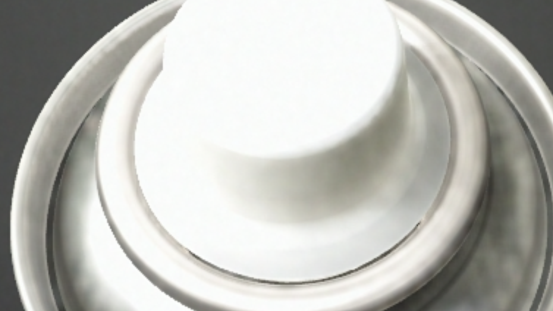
The camera depth at the spot at pixel (470,33) is 0.120 m.
From the lens, the spot at pixel (541,52) is about 0.286 m away.
Measured from the camera, the spot at pixel (418,248) is 0.097 m away.
Judging by eye, the spot at pixel (373,189) is 0.096 m from the camera.
Going straight from the spot at pixel (470,33) to the spot at pixel (173,231) covers 0.038 m.
The camera depth at the spot at pixel (173,231) is 0.100 m.
